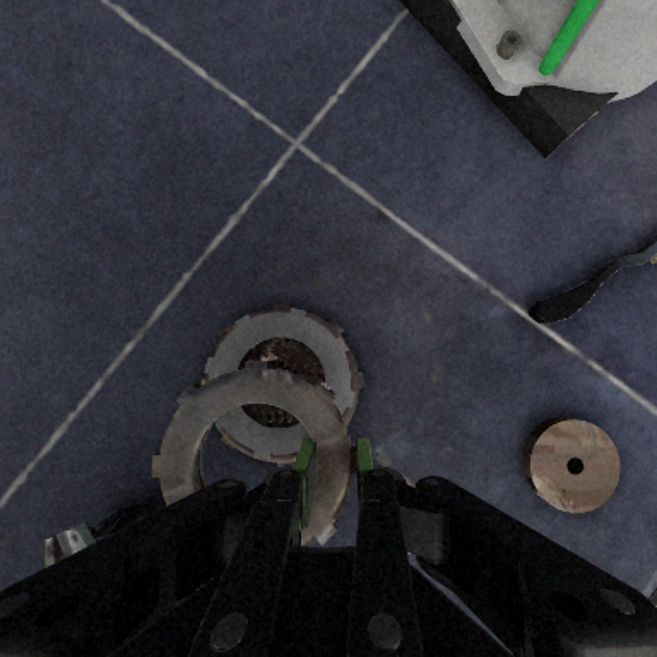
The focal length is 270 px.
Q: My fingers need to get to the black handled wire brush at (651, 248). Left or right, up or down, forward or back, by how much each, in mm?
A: 226 mm to the right / 130 mm up / 47 mm forward
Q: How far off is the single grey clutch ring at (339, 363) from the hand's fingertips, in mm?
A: 64 mm
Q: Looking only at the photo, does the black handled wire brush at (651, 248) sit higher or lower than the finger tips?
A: higher
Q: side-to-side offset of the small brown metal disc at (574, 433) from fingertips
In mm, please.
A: 165 mm to the right
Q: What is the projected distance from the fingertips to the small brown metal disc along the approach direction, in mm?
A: 45 mm
